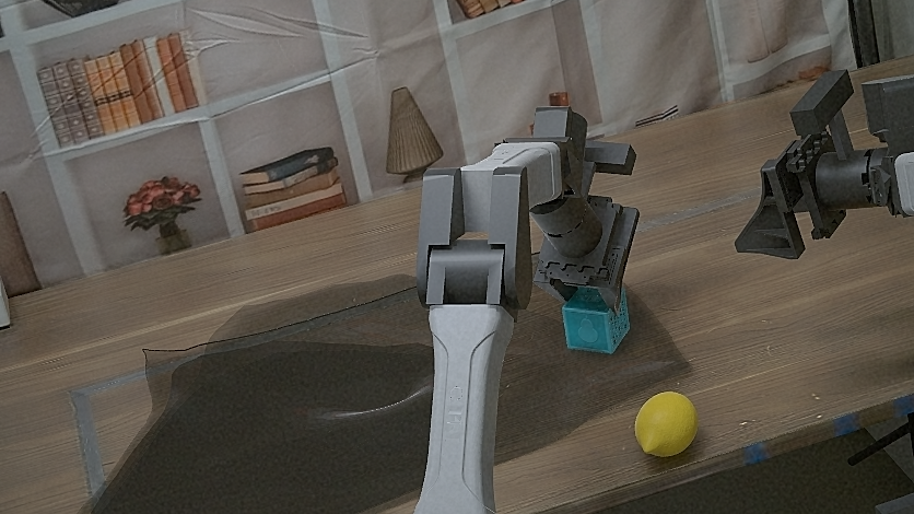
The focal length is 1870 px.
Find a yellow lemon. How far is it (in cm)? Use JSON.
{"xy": [671, 412], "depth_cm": 184.6}
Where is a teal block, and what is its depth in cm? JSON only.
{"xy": [589, 329], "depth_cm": 204.1}
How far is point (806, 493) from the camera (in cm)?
320.1
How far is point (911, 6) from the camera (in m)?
2.73
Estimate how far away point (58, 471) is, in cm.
198.8
